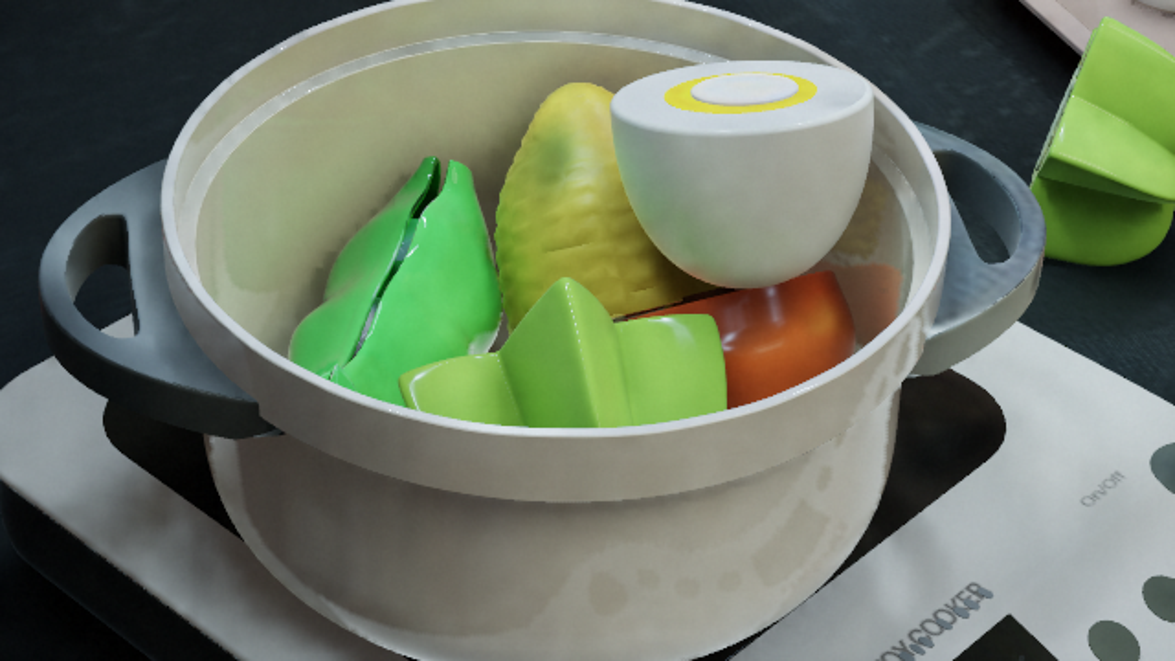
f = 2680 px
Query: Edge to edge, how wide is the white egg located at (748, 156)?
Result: That'd be about 3.7 cm.
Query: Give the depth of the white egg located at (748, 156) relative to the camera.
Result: 39.0 cm.
